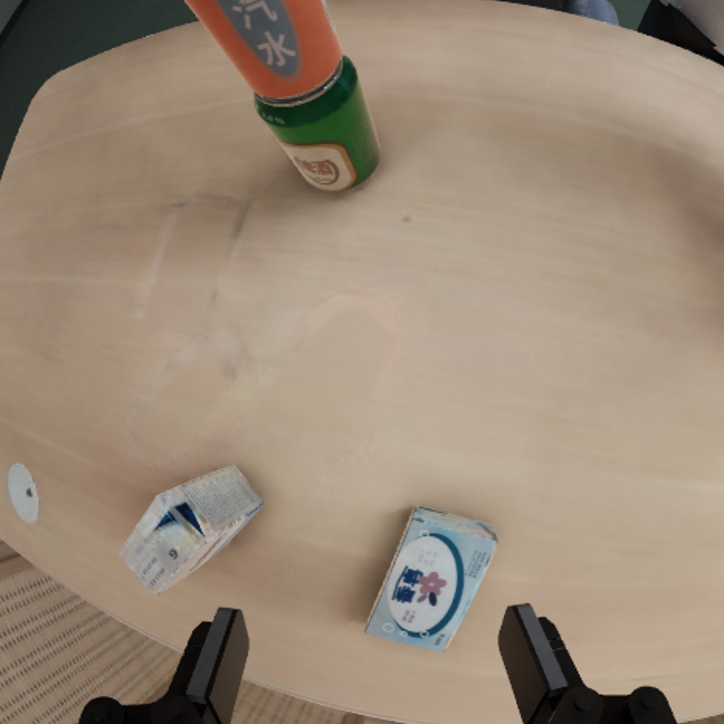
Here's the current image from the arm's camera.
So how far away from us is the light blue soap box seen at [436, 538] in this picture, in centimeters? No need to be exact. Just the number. 25
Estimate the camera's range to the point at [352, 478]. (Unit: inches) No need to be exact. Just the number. 12
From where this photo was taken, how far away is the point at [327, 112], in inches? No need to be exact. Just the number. 8
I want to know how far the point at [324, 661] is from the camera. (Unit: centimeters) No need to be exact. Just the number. 29
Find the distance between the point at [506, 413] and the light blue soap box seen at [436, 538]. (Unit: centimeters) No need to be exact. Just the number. 10
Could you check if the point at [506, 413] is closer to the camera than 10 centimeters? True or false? false
